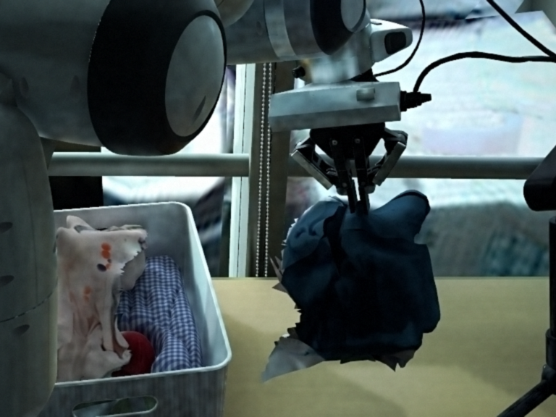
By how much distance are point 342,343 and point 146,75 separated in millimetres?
693

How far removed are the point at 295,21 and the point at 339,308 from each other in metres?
0.387

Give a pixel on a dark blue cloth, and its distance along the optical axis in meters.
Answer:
(342,274), 1.097 meters

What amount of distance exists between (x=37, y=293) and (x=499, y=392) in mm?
979

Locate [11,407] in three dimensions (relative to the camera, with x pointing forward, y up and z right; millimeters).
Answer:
(527, -112, -150)

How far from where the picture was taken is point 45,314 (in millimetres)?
530

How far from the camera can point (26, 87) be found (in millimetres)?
514

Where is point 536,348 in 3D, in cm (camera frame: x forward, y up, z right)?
(144.7, -21.2, 39.2)

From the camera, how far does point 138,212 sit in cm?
143.3

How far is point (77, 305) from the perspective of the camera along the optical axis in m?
1.265

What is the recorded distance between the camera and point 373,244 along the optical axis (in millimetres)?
1079

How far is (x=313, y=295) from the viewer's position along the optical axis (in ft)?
3.702

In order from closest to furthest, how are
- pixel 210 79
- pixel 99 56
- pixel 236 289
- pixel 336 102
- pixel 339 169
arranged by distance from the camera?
pixel 99 56
pixel 210 79
pixel 336 102
pixel 339 169
pixel 236 289

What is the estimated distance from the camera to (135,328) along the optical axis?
1335 millimetres

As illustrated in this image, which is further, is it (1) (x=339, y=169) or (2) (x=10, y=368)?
(1) (x=339, y=169)

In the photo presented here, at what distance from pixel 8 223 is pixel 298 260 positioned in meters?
0.665

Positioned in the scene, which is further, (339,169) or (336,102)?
(339,169)

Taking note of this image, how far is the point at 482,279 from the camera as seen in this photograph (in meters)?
1.588
